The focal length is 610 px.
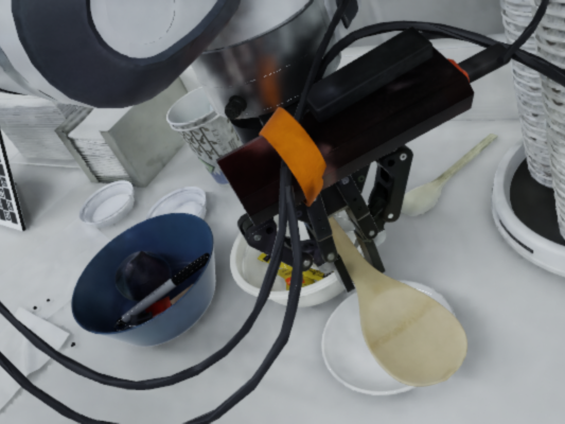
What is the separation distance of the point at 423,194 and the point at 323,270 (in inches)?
9.71

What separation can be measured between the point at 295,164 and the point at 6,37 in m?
0.141

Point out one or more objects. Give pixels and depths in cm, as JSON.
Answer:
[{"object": "pen", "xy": [137, 308], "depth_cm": 68.7}, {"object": "wooden cooking spoon", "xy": [434, 352], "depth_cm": 39.7}]

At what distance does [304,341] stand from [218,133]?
0.312m

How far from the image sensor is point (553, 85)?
1.437 ft

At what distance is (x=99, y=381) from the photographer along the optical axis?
0.312 meters

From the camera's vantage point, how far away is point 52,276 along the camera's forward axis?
2.783 ft

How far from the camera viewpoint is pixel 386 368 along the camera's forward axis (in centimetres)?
40.0

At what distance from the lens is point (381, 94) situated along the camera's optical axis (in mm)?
321

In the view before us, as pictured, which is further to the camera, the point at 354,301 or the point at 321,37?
the point at 354,301

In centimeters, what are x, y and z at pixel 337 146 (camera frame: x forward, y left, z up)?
(30.9, -2.8, 3.3)

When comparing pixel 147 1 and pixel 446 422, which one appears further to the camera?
pixel 446 422

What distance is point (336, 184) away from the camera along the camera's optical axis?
1.385ft

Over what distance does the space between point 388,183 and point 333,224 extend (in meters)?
0.097

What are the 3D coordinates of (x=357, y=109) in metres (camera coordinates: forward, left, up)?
(0.319, -0.039, 0.053)

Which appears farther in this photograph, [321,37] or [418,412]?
[418,412]

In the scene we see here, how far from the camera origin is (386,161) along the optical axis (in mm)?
429

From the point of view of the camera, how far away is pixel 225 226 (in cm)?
78.3
